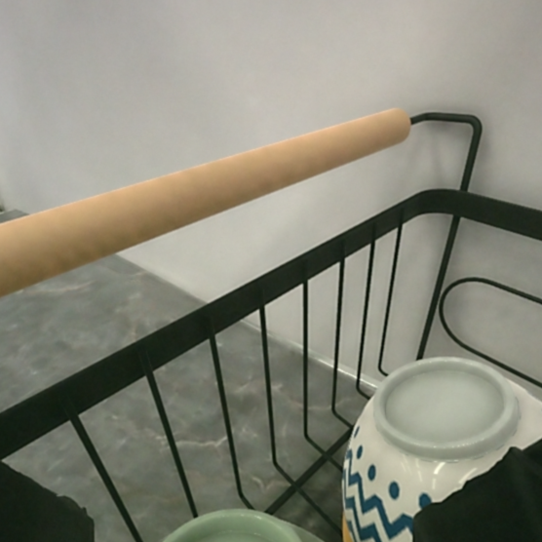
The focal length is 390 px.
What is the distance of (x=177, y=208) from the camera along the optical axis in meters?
0.13

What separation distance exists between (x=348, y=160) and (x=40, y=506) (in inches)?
6.53

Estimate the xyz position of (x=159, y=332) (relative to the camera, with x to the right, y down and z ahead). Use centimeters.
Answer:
(-3.8, 2.1, 13.3)

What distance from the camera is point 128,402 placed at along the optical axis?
1.004ft

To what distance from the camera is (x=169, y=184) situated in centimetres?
12.8

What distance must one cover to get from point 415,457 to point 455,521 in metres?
0.08

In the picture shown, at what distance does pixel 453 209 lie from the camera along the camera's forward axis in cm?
22.7

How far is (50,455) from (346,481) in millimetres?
216

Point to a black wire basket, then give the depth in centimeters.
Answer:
[274,169], 15.1 centimeters

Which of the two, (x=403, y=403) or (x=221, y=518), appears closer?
(x=221, y=518)

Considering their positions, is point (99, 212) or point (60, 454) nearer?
point (99, 212)

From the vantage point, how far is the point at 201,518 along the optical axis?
139 millimetres

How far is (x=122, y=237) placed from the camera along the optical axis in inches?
4.70

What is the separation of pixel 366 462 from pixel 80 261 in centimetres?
12.9

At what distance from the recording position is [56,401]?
116 mm

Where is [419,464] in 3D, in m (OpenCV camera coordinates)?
(0.053, 0.069, 0.135)

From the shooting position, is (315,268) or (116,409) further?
(116,409)

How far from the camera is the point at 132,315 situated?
40.3cm
